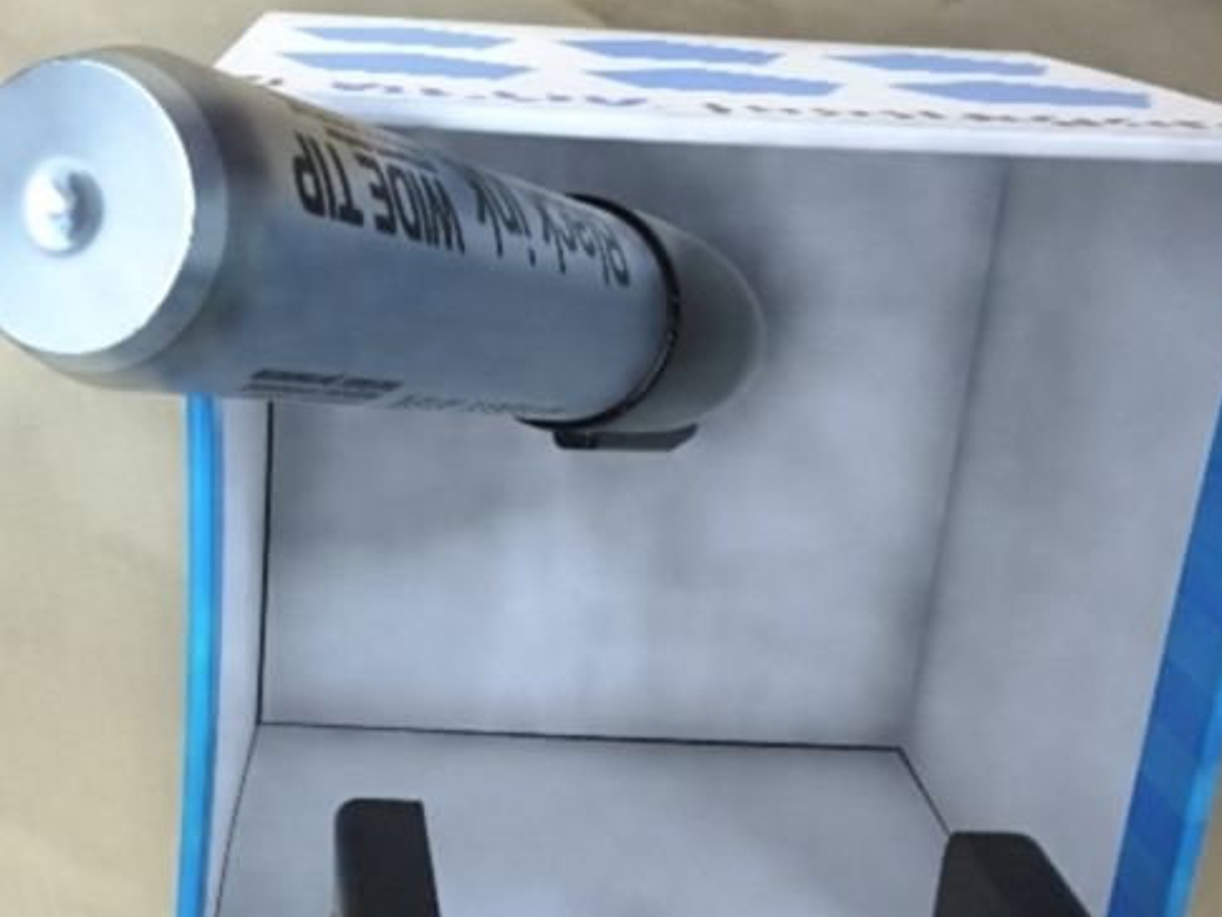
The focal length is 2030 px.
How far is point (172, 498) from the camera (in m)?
0.260
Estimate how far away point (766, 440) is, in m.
0.254
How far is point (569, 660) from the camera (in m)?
0.266
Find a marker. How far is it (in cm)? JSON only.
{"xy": [289, 296], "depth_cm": 12.7}
